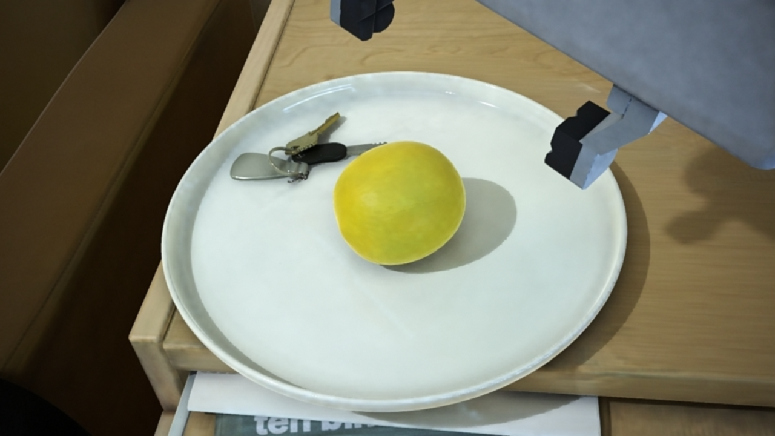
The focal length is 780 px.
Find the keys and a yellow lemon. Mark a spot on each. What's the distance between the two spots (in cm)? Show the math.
Keys: at (255, 166), depth ~ 50.4 cm
Yellow lemon: at (381, 223), depth ~ 40.1 cm
Offset in the image plane ~ 9.0 cm
Depth offset = 50.4 - 40.1 = 10.3 cm
Total distance = sqrt(offset in the image plane**2 + depth offset**2) = sqrt(9.0**2 + 10.3**2) = 13.7 cm
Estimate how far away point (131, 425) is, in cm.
60.4
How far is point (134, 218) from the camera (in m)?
0.599
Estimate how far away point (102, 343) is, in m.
0.555
